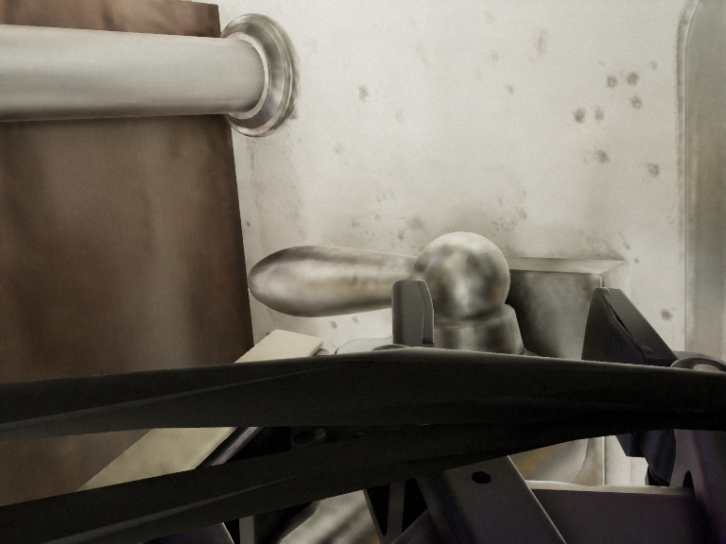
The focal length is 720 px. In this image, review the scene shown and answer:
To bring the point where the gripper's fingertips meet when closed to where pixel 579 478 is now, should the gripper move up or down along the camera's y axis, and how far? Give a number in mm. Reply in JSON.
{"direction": "down", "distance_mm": 48}

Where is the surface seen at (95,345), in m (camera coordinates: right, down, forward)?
(-0.093, 0.026, 0.253)

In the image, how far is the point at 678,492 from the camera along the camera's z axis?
9.9 cm

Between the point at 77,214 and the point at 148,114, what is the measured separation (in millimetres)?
42

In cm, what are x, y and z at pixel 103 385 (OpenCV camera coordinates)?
(-1.5, 0.7, 4.3)

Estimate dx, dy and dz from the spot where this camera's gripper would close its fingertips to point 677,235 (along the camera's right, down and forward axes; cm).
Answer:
(5.0, -2.0, 1.9)

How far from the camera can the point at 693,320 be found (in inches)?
7.50

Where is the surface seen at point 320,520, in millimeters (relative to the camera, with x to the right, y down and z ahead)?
(-9, 51, 147)

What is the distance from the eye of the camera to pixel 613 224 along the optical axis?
7.95 inches

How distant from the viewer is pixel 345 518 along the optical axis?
0.15 metres

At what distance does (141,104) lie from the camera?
23.1cm

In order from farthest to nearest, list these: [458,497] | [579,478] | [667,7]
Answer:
[579,478] > [667,7] > [458,497]

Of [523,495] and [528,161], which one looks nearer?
[523,495]

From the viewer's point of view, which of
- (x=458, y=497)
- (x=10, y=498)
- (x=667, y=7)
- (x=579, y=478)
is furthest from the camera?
(x=10, y=498)

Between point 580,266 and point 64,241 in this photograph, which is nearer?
point 580,266

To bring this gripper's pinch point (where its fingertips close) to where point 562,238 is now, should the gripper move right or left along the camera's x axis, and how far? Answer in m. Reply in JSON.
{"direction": "right", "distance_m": 0.025}

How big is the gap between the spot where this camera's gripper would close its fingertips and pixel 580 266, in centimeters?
4.0

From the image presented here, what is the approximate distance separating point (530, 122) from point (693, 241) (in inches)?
2.24

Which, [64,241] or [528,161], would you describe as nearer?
[528,161]

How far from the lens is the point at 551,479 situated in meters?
0.18

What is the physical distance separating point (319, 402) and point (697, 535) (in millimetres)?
68

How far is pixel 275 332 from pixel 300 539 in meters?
0.04

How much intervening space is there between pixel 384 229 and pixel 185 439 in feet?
0.54

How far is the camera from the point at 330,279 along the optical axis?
0.20m

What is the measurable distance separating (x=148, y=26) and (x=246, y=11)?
37mm

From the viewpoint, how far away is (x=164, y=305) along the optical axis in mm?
274

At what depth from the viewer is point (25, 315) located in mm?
233
